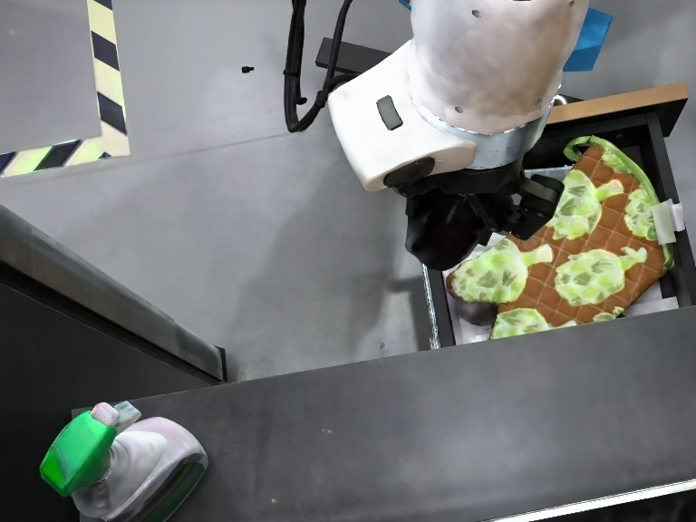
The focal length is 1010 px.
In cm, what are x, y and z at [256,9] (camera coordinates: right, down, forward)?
(-18.7, -51.8, 208.3)

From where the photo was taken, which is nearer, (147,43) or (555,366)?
(555,366)

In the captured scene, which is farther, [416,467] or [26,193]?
[26,193]

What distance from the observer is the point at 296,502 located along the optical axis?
993 millimetres

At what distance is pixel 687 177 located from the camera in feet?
6.207

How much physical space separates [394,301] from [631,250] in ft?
2.776

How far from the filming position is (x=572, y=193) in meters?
1.103

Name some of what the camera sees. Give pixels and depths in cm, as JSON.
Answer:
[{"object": "fridge", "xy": [59, 275], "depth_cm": 108.3}]

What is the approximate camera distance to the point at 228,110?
2035 mm

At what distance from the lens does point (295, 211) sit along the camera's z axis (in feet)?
6.449

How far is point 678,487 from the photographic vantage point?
66.0 cm

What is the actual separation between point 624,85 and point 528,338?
109.1 cm

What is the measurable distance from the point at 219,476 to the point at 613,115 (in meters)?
0.569

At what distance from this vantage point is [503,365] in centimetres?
100.2

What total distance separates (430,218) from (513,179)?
0.124m

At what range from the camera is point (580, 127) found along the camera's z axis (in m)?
1.121

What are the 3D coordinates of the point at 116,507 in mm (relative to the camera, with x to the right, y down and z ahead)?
(-197, 210, 861)

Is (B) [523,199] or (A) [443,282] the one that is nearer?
(B) [523,199]
